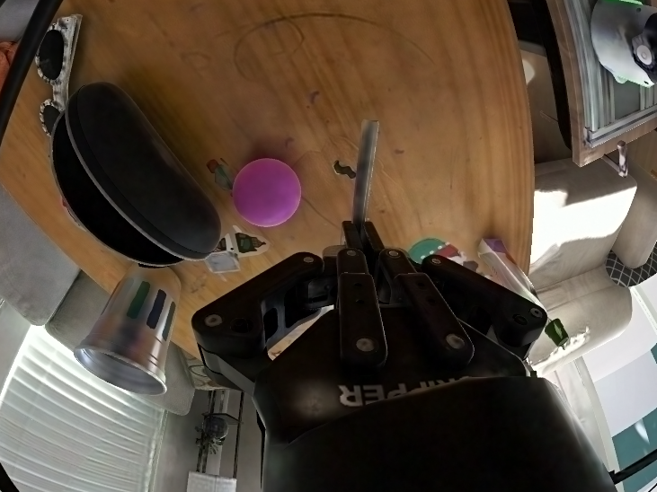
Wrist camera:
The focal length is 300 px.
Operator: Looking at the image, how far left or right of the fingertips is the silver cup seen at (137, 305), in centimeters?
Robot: left: 18.6cm
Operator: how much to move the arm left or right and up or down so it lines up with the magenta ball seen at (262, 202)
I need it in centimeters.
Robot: left: 5.6cm and up: 1.2cm
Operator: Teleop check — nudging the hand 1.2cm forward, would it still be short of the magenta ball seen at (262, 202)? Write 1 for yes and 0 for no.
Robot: 1
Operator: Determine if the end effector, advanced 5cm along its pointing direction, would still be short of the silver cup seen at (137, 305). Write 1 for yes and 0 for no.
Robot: 0
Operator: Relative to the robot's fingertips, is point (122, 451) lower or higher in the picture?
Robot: lower
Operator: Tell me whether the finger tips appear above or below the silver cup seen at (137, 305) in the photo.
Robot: above
